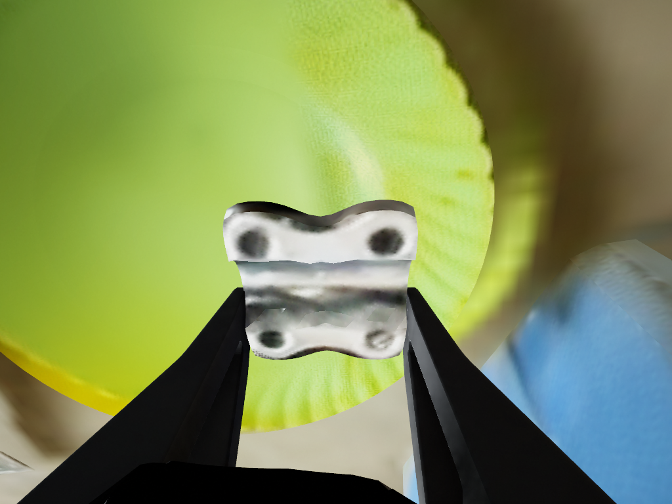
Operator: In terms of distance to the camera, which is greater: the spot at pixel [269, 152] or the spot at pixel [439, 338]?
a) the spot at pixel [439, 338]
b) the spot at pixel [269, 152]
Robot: b
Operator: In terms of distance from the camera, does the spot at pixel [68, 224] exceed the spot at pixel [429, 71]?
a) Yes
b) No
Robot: a
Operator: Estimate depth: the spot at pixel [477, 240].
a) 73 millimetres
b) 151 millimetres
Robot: b
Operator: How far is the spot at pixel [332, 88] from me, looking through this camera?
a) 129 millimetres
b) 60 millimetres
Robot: a
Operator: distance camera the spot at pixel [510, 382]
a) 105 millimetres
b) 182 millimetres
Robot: b
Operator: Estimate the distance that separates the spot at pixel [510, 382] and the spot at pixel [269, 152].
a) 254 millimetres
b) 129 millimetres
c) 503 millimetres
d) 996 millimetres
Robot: b
